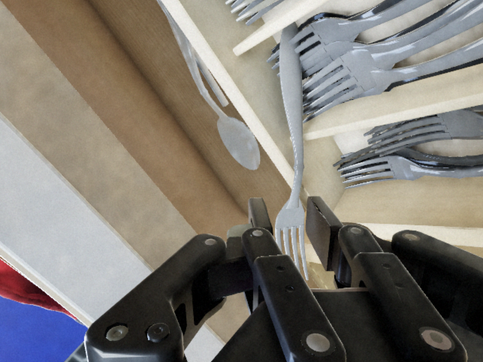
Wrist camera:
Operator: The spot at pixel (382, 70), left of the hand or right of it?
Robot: right
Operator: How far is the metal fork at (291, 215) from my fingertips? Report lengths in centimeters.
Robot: About 5.3 centimeters from the metal fork at (291, 215).
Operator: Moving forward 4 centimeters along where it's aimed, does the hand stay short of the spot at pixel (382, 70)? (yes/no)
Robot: no
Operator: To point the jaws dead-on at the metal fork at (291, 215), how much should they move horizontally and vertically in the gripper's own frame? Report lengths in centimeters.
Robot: Shift 1.6 centimeters right and 2.2 centimeters down.
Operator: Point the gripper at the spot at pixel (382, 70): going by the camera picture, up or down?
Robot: That's a move up.
